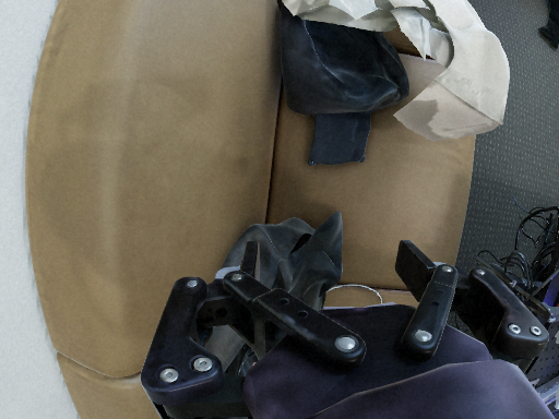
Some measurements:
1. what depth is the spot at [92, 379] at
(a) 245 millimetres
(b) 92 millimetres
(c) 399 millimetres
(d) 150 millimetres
a
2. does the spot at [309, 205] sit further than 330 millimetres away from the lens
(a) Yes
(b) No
a
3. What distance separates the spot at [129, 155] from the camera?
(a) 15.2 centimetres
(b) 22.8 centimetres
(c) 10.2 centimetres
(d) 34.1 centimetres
b
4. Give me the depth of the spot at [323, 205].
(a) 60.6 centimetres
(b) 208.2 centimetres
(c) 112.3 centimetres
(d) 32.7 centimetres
a
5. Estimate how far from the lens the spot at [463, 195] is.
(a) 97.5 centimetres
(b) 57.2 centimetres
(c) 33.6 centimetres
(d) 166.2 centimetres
b
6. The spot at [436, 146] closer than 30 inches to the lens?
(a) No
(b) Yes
b
